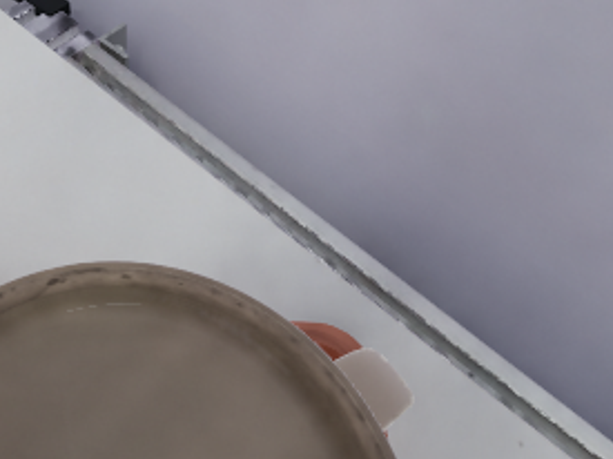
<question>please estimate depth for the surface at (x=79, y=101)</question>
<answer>307 millimetres</answer>
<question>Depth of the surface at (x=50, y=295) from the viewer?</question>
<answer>89 millimetres</answer>
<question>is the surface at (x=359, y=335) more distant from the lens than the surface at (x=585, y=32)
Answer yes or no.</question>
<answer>yes</answer>
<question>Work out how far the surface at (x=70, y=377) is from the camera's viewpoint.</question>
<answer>86 millimetres</answer>
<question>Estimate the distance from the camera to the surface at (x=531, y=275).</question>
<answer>322 millimetres</answer>
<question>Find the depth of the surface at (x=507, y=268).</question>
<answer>328 millimetres</answer>
